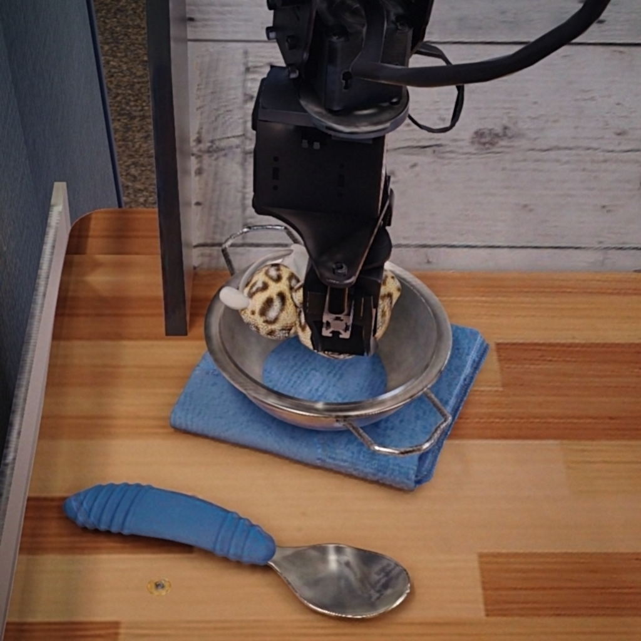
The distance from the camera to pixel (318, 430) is 0.593m.
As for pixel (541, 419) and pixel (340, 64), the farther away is pixel (541, 419).
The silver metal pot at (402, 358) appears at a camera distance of 0.620m.
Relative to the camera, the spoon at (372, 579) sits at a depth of 0.547m.
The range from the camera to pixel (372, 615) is 0.530m.
